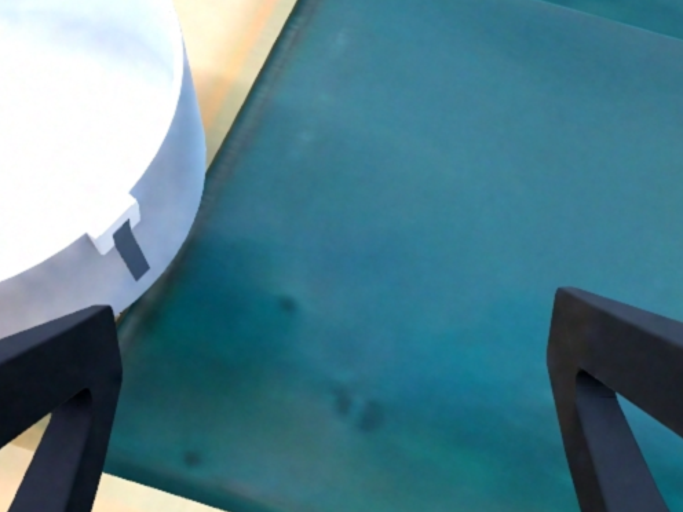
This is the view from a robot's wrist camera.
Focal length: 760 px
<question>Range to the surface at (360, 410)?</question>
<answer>11.9 inches.</answer>
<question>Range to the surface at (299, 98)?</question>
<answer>14.3 inches.</answer>
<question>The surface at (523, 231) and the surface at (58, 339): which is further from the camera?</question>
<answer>The surface at (523, 231).</answer>
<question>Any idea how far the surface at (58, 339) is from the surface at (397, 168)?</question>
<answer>10.3 inches.</answer>
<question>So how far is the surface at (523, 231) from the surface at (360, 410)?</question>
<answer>4.2 inches.</answer>
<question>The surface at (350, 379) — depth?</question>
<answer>12.1 inches.</answer>
